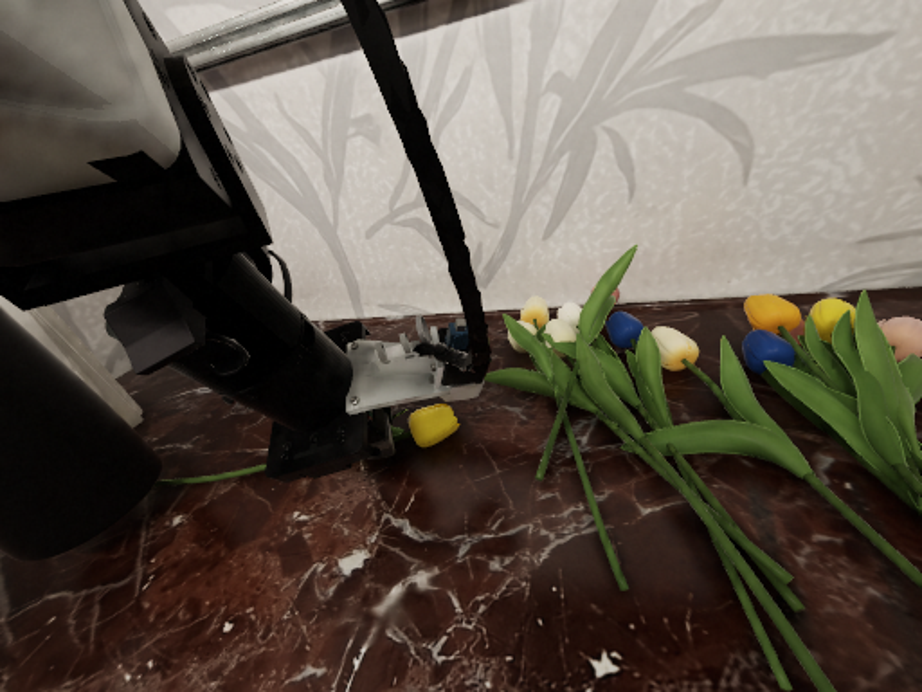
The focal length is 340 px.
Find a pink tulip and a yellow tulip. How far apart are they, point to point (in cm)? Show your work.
Pink tulip: pixel (904, 330), depth ≈ 27.9 cm
Yellow tulip: pixel (438, 427), depth ≈ 29.7 cm
Offset in the image plane ≈ 39.3 cm
Depth offset = 29.7 - 27.9 = 1.8 cm
Distance = sqrt(offset in the image plane^2 + depth offset^2) = sqrt(39.3^2 + 1.8^2) = 39.3 cm
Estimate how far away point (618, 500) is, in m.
0.234
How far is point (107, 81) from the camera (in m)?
0.064
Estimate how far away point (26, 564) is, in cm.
27.3
